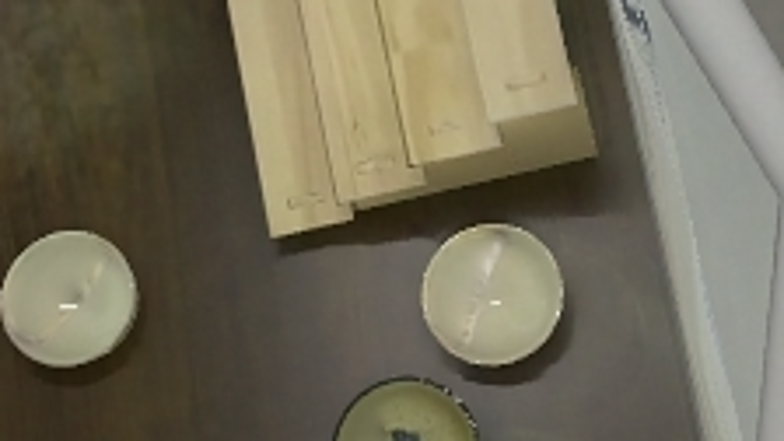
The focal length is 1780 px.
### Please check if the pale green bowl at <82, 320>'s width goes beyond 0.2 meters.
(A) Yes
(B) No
B

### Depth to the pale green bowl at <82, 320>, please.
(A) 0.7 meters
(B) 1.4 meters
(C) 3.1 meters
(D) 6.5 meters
B

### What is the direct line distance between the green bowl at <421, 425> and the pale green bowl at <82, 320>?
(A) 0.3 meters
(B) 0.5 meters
A

